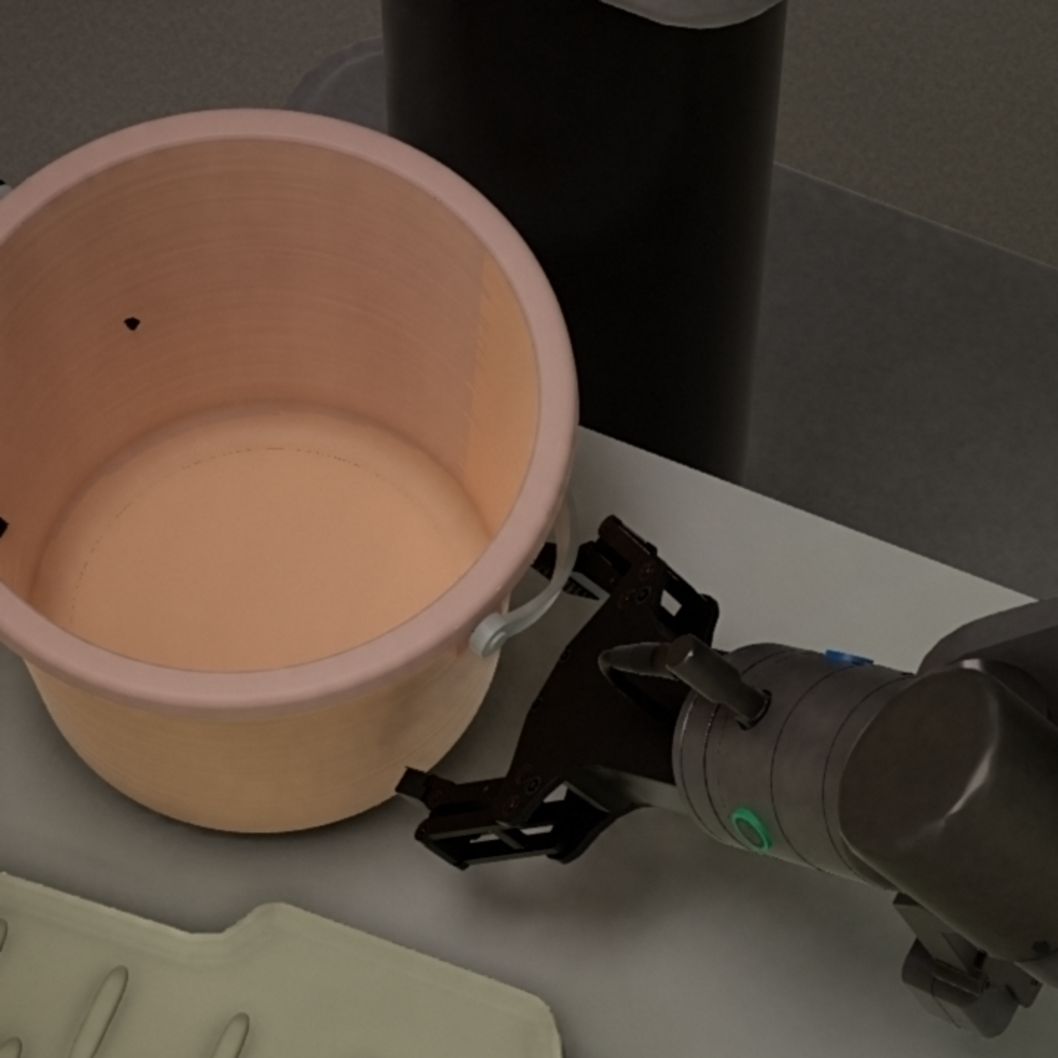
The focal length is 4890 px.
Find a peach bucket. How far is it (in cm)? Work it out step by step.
Location: (316, 568)
Edges: (289, 110), (289, 830)
Size in pixels = 830 - 110 = 720 px
Physical size ≈ 21.9 cm
Distance from the camera = focal length · physical size / size in pixels = 4890 · 21.9 / 720 = 148.7 cm
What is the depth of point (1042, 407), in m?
2.14
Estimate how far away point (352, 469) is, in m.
1.56
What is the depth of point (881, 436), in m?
2.13
